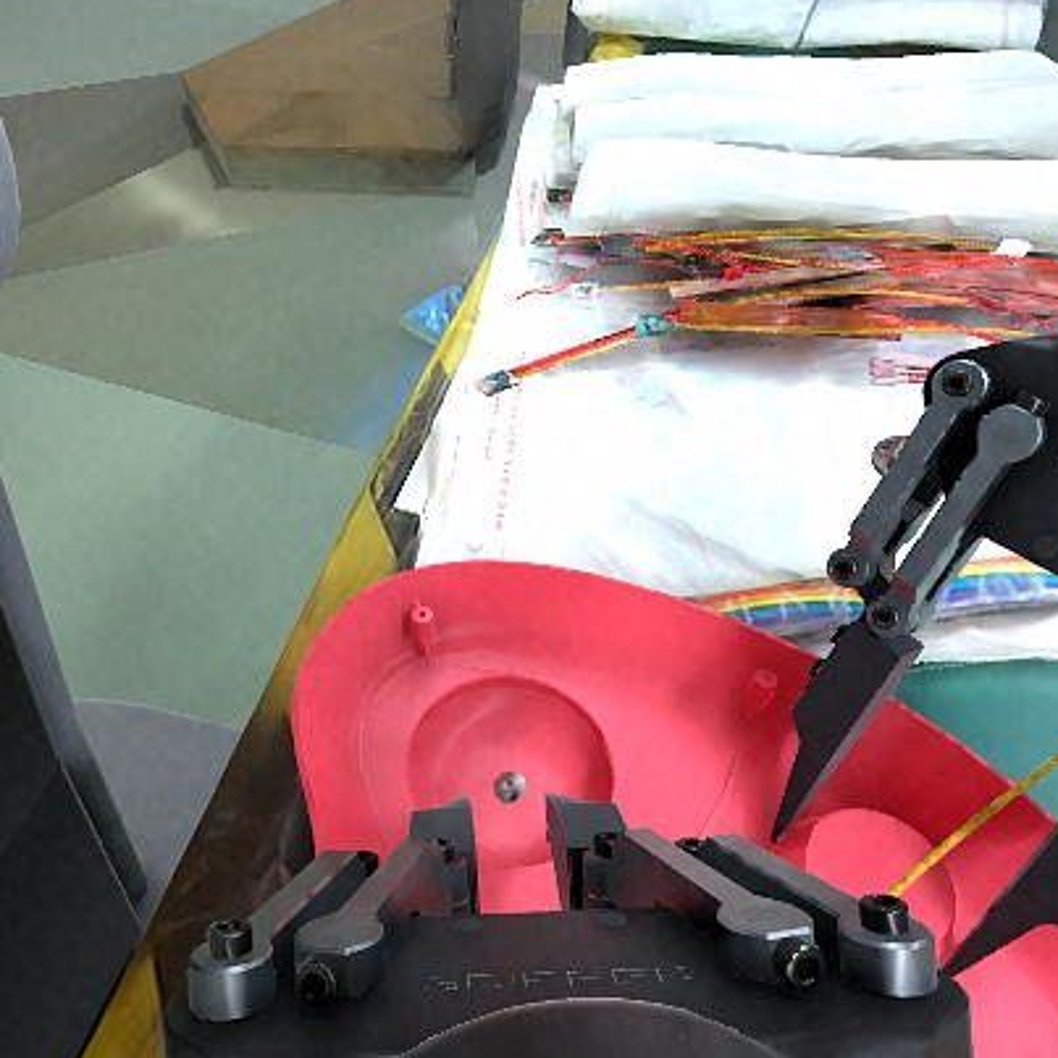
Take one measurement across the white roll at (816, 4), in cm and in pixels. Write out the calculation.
Actual size ~ 29.8 cm
Opposite edges: (572, 0), (1044, 8)
Size in pixels = sqrt((1044 - 572)**2 + (8 - 0)**2) = 472 px
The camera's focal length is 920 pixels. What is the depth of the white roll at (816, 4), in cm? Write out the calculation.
Depth = focal length * actual size / size in pixels = 920 * 29.8 / 472 = 58.1 cm
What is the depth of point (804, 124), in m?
0.46
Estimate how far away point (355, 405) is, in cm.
147.7
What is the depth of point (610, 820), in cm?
17.7
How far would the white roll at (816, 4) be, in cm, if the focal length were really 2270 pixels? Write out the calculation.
Depth = focal length * actual size / size in pixels = 2270 * 29.8 / 472 = 143.3 cm
